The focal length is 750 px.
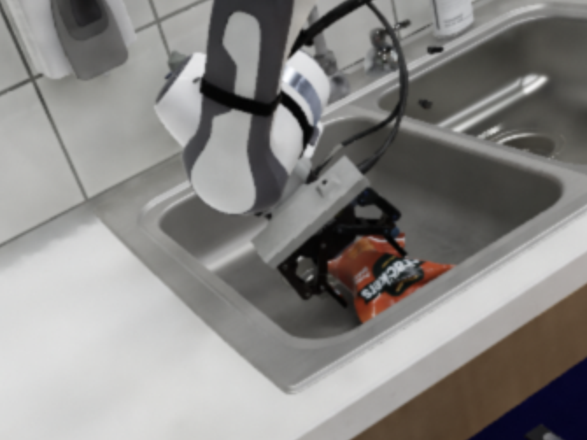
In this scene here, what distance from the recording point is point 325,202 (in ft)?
2.52

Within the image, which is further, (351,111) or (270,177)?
(351,111)

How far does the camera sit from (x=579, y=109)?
48.93 inches

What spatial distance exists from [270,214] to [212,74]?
26.9 centimetres

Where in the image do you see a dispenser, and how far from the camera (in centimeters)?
[95,20], 93.5 centimeters

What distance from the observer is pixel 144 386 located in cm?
71.7

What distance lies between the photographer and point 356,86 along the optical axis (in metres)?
1.21

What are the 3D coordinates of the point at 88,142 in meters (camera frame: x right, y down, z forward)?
(-0.303, -0.115, 1.092)

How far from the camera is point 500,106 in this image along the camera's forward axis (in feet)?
4.26

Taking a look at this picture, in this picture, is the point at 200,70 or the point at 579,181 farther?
the point at 579,181

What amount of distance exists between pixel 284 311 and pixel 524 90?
0.61m

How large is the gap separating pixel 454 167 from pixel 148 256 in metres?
0.41

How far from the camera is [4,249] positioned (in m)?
1.05

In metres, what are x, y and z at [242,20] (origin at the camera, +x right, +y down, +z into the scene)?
(-0.038, -0.147, 0.561)

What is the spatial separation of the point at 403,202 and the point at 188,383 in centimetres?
51.3

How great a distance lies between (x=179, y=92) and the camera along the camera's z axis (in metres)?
0.76

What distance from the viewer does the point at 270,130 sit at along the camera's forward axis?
639mm

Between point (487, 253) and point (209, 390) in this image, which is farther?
point (487, 253)
